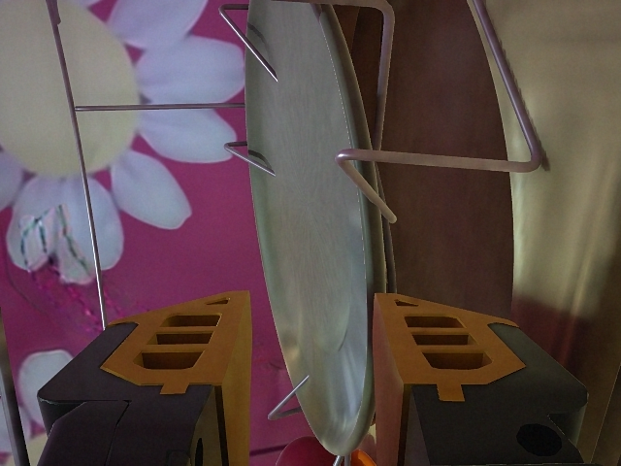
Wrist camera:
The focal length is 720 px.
Horizontally, the spot at column 258, row 140 is offset from the gripper to the left.
Ignoring sideways offset, the spot at column 467, row 264 is ahead of the fingertips along the approach axis by 7.5 cm.
The spot at column 128, row 225 is located 21.3 cm from the end effector's fingertips.
Moving straight along its axis, the tool tip reaches the level of the spot at column 258, row 140 after 15.5 cm.
In the photo, the spot at column 467, row 264 is found to the right of the gripper.
